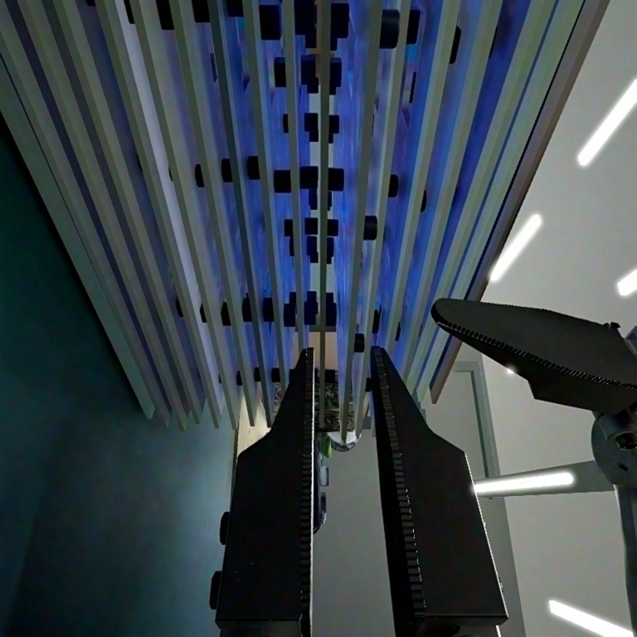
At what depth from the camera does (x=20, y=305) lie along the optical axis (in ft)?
0.333

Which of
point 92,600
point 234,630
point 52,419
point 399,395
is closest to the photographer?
point 234,630

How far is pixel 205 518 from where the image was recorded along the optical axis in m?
0.270

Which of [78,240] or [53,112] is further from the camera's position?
[78,240]

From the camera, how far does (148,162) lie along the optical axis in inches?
3.86

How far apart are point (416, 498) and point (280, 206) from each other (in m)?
0.091

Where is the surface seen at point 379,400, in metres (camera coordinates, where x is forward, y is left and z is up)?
(0.096, -0.013, -0.018)

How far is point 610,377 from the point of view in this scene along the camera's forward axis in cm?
10.5

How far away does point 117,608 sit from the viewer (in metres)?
0.151

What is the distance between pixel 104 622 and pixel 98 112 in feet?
0.501

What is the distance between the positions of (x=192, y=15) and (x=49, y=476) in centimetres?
11.3

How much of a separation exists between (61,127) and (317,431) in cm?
56.7

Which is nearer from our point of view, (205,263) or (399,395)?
(399,395)

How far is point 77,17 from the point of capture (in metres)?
0.081

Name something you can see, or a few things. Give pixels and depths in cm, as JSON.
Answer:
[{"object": "blue panel", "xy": [298, 11], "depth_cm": 8.5}]

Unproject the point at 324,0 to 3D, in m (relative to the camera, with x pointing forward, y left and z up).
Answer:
(0.076, -0.001, 0.056)

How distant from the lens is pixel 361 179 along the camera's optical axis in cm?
7.9

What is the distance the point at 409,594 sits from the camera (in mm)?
65
